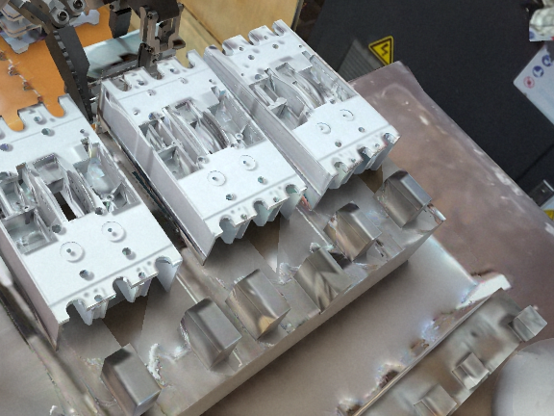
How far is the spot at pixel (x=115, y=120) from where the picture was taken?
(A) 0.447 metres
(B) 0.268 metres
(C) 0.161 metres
A
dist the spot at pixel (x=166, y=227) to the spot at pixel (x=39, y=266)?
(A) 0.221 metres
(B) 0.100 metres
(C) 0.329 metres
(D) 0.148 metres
B
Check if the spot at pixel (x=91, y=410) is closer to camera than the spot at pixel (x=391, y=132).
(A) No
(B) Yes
B
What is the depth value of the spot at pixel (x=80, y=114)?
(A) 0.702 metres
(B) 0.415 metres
B
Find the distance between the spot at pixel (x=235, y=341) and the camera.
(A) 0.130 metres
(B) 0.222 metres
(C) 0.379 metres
C
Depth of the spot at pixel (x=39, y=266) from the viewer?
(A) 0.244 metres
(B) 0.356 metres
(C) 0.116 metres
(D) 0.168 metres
B
